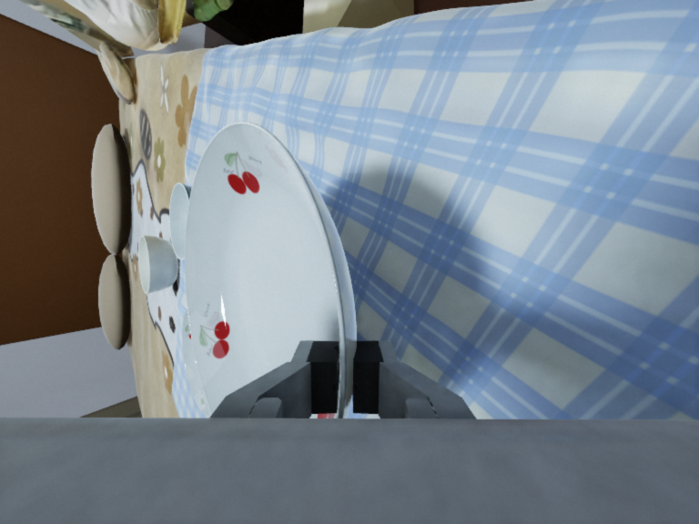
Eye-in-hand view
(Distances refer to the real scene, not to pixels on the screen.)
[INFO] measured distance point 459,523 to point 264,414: 3.9cm.
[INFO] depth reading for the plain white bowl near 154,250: 50.7cm.
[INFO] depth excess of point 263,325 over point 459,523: 13.5cm.
